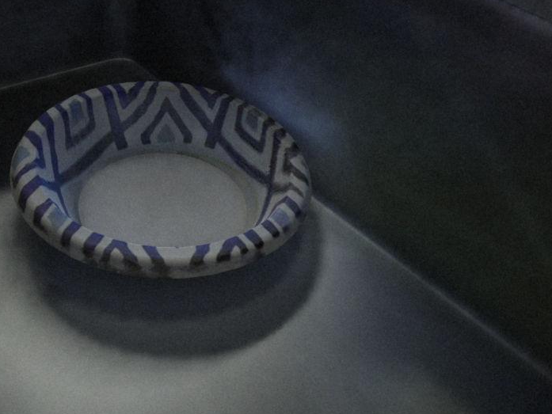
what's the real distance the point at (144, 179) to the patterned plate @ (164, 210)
2.8 centimeters
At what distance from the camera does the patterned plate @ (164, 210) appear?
30.5 centimeters
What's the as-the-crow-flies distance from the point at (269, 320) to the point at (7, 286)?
12.2 centimeters
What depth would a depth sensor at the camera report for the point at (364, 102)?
28.5 centimeters
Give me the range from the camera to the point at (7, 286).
25.3 centimeters
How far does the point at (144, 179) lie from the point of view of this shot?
32.1 centimeters
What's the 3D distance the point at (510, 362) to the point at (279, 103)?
18.7 centimeters
